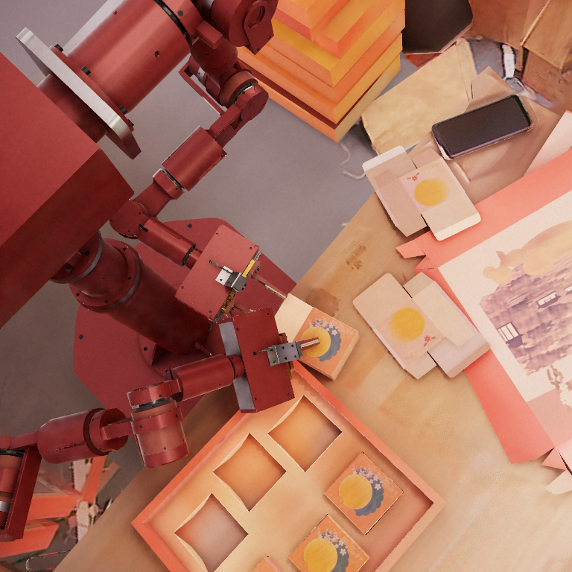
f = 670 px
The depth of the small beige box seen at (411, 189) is 116.3 centimeters.
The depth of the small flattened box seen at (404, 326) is 109.7 centimeters.
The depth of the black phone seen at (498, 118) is 117.2 centimeters.
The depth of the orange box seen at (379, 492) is 98.9 centimeters.
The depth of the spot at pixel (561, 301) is 104.9 centimeters.
